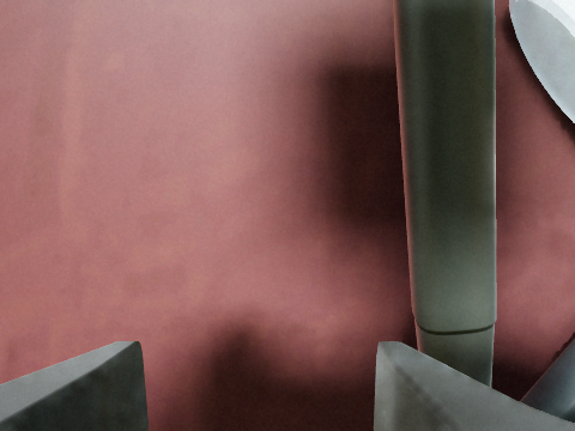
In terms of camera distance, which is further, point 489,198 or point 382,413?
point 489,198

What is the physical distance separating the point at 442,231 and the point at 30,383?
0.078 metres

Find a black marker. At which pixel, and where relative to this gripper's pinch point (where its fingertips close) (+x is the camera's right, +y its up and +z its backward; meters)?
(431, 47), offset (0.025, 0.046, -0.023)

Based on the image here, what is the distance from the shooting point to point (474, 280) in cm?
12.7

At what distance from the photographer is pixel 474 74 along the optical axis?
115 millimetres

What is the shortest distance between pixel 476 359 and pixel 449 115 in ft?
0.148

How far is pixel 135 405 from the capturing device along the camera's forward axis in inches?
3.35

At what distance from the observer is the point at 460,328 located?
13.1 centimetres

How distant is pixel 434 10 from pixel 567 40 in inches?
0.85

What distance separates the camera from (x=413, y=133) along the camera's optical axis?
0.120 m

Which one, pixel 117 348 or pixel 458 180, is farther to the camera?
pixel 458 180

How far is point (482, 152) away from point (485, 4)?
0.075 feet

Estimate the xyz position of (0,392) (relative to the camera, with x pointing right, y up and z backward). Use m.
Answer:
(-0.022, -0.014, -0.060)

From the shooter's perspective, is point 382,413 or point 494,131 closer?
point 382,413

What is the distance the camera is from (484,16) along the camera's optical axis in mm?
112

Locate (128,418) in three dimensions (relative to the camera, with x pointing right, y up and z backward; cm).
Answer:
(-1.7, -2.2, -8.2)

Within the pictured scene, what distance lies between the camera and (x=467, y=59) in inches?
4.49

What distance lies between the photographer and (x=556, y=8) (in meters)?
0.110
